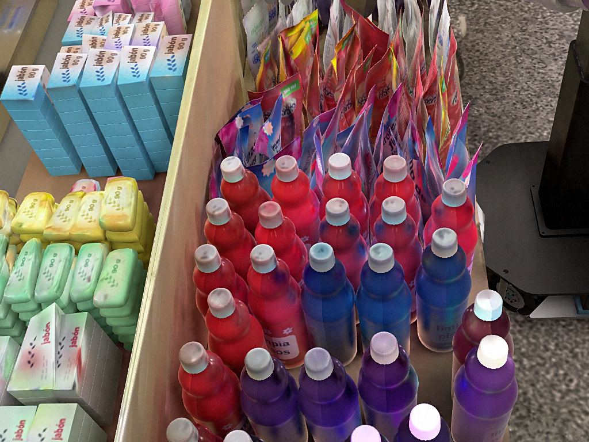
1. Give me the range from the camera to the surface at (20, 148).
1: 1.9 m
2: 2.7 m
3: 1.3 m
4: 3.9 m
2
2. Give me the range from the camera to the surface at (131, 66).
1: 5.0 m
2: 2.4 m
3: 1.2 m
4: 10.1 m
3
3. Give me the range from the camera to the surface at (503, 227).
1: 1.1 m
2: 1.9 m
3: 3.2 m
2
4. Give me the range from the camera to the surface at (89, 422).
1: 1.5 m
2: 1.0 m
2
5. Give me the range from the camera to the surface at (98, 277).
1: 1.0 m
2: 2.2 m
1
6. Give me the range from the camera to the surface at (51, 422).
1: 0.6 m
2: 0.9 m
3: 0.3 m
2
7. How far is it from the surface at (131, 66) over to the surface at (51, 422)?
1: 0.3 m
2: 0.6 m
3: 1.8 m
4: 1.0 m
2
